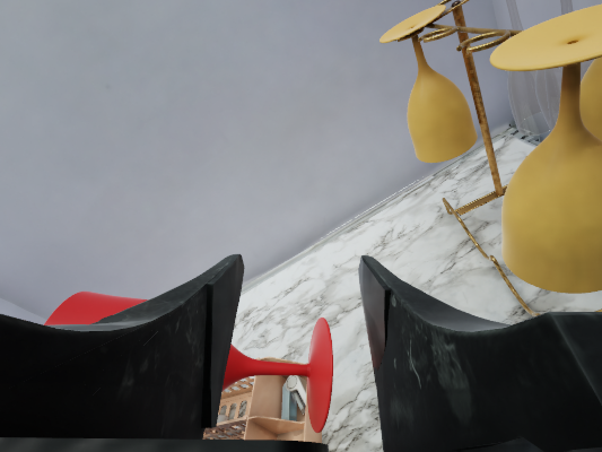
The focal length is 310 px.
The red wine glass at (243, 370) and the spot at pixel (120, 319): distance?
0.155 m.
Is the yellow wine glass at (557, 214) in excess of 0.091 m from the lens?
Yes.
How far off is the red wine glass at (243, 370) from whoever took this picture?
0.212 m.
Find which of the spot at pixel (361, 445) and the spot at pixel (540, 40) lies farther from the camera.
The spot at pixel (361, 445).
